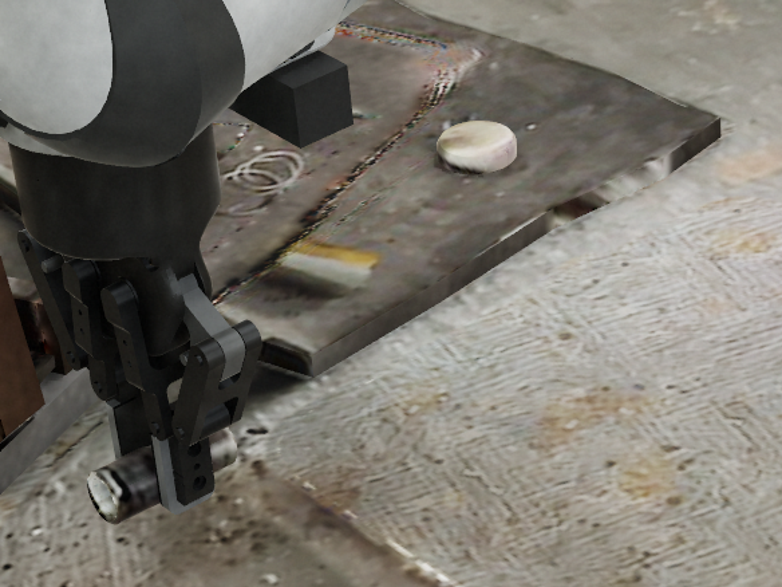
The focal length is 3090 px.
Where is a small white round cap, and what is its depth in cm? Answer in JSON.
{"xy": [482, 152], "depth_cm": 157.0}
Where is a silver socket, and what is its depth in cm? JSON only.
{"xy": [123, 487], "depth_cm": 120.0}
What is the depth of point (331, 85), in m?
1.14
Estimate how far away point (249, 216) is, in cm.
155.2
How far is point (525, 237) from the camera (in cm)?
153.2
